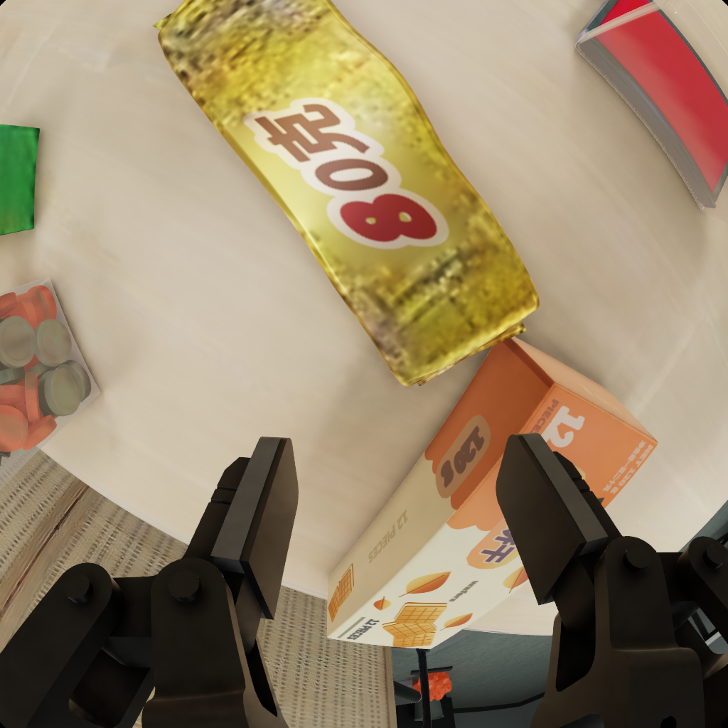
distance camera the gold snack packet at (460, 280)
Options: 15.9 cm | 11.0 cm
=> 11.0 cm
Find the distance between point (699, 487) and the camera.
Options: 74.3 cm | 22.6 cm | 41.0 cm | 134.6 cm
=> 22.6 cm
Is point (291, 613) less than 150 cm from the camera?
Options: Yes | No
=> Yes
